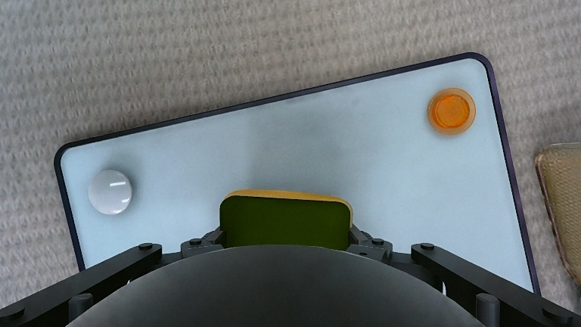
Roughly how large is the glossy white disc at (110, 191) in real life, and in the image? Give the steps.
Physical span ≈ 2.9 cm
Edges: (110, 170), (110, 214)
Span in the image = 214 - 170 = 44 px
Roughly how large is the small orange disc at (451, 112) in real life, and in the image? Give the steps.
Physical span ≈ 3.0 cm
Edges: (451, 87), (451, 135)
Span in the image = 135 - 87 = 48 px
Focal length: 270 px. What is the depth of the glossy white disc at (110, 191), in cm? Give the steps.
Distance from the camera = focal length * physical span / span in the image = 270 * 2.9 / 44 = 17.8 cm
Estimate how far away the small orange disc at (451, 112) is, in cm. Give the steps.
Distance from the camera = focal length * physical span / span in the image = 270 * 3.0 / 48 = 16.9 cm
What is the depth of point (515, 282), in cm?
17.8
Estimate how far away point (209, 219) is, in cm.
18.2
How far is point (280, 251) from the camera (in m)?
0.030
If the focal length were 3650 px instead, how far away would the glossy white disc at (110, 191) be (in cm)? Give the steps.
Distance from the camera = focal length * physical span / span in the image = 3650 * 2.9 / 44 = 240.6 cm
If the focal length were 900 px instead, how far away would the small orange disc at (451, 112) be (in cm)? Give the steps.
Distance from the camera = focal length * physical span / span in the image = 900 * 3.0 / 48 = 56.2 cm
